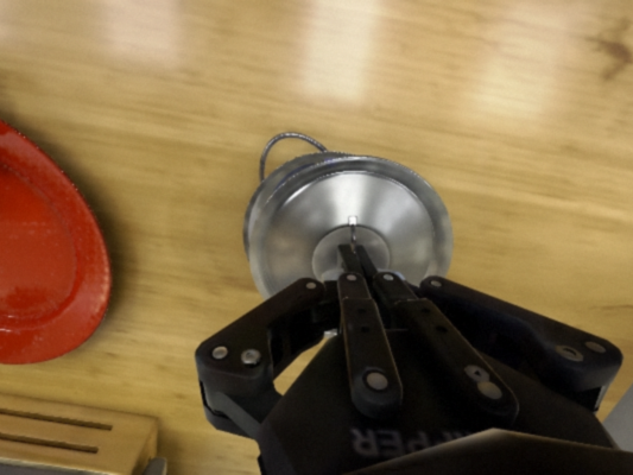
From the camera's point of view, is the spot at (67, 264) more than 0.38 m away? Answer in JSON.
=> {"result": false}
Give me the depth of the spot at (538, 48). Give it in m. A rough figure will do. Answer in JSON.
=> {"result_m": 0.23}
Seen from the camera, which is farther off, the spot at (316, 406) or the spot at (285, 222)? Answer in JSON.
=> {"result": "spot at (285, 222)"}
the depth at the spot at (232, 430)? Give it in m. A rough figure will do. Answer in JSON.
=> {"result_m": 0.09}
Tell me the distance between the spot at (232, 430) and the spot at (316, 406). Give it in m. A rough figure will do. Answer in JSON.
=> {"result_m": 0.03}
Let me know the depth of the spot at (207, 61). Give it in m. A rough figure will do. Answer in JSON.
=> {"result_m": 0.21}
